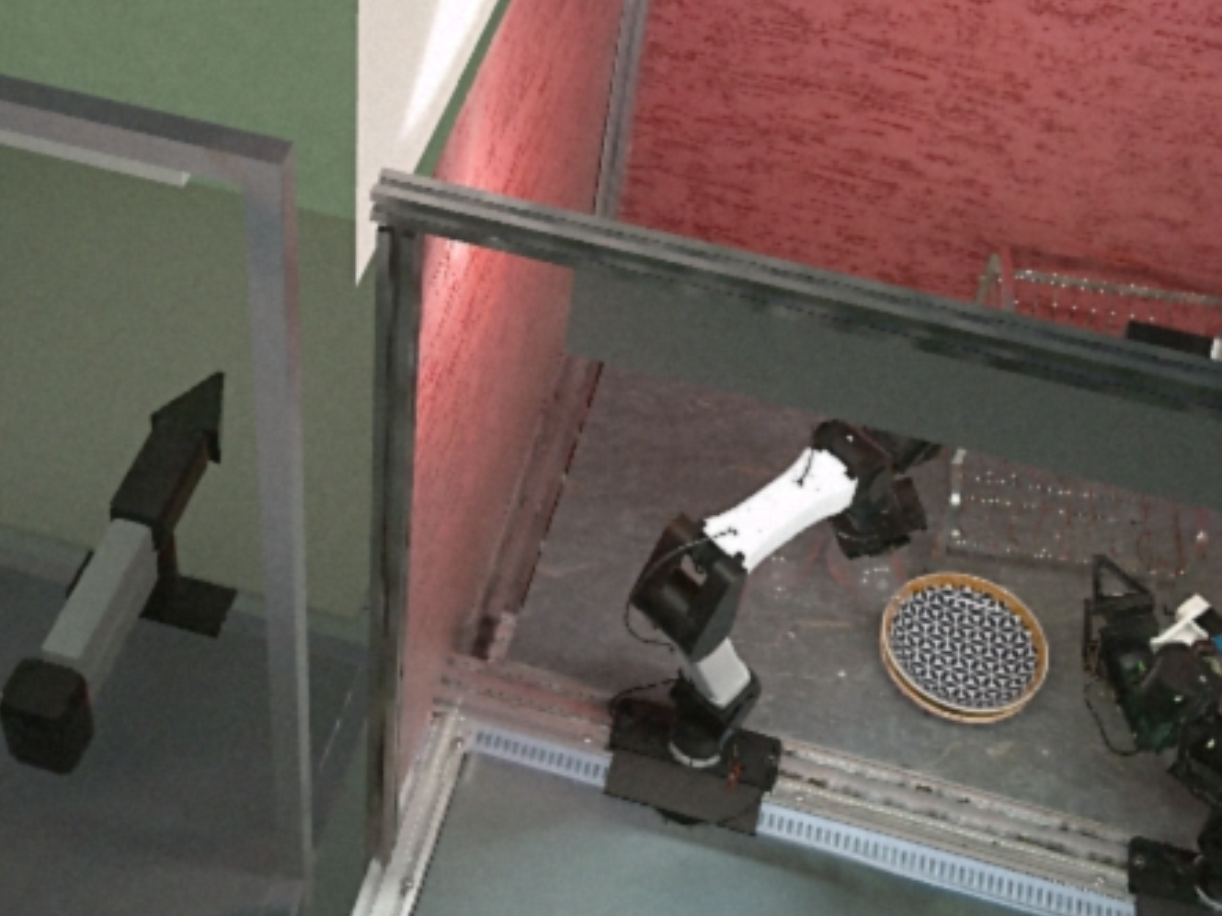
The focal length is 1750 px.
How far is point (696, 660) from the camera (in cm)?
177.0
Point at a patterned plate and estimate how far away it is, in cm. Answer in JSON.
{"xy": [930, 646], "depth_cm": 218.6}
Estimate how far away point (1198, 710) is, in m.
1.795
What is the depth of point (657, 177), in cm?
252.4
